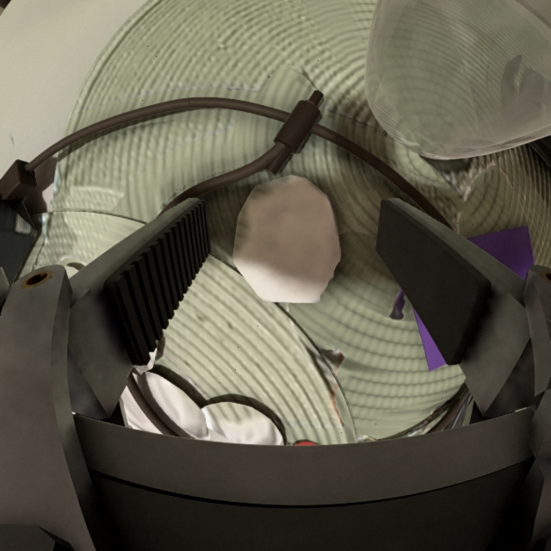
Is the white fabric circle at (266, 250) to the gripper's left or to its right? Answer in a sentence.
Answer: Pretty sure it's left.
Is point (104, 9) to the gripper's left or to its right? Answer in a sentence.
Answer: Pretty sure it's left.
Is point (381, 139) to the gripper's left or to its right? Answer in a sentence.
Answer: Pretty sure it's right.
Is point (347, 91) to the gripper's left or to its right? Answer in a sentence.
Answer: Pretty sure it's right.
